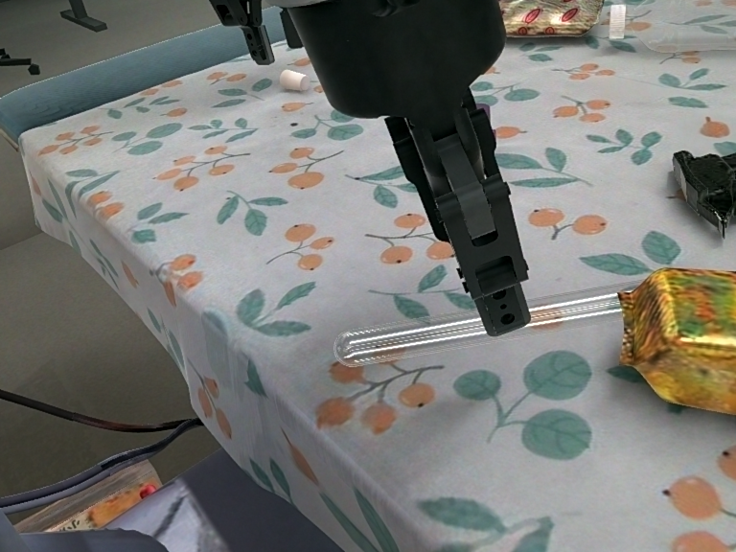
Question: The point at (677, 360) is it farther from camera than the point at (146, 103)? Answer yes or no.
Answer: no

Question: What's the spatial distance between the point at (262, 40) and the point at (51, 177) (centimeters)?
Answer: 23.9cm or so.

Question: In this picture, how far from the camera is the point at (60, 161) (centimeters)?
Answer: It's about 65.7cm away.

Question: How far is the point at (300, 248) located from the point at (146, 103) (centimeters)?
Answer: They're about 38.3cm apart.

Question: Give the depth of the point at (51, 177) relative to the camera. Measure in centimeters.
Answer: The camera is 64.9cm from the point at (51, 177).

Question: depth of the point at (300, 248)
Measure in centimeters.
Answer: It's roughly 47.4cm from the lens.

